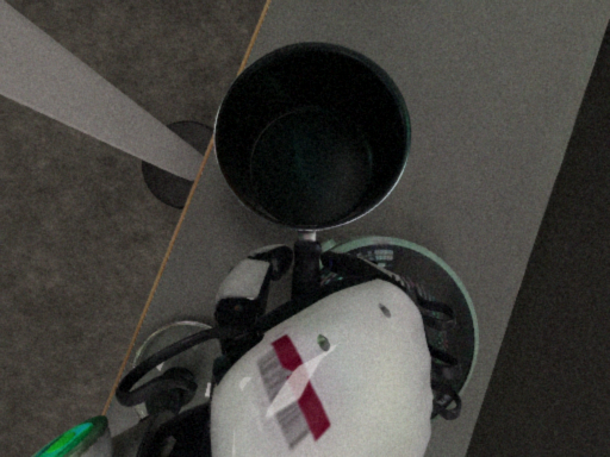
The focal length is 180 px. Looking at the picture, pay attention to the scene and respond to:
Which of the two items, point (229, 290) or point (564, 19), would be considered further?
point (564, 19)

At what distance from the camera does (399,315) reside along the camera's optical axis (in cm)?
7.6

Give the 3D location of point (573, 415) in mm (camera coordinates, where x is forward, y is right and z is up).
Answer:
(680, 991, -692)

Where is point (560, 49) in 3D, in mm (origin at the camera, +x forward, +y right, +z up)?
(338, 469, 329)

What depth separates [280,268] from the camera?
16.0 centimetres

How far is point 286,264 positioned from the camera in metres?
0.170

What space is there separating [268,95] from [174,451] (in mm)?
286

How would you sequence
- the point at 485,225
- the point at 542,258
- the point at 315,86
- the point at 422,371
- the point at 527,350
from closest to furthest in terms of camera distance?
the point at 422,371
the point at 315,86
the point at 485,225
the point at 527,350
the point at 542,258

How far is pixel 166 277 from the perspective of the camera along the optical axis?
0.326 metres

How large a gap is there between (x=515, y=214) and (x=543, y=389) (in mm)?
1037

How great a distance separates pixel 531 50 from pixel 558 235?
105.9 centimetres

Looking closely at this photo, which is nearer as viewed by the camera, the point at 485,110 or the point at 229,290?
the point at 229,290

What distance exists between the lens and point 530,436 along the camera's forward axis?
0.760m

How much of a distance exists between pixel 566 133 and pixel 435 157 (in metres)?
0.241

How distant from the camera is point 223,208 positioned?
0.330 metres

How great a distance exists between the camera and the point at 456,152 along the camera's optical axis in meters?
0.332

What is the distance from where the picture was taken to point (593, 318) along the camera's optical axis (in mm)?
713
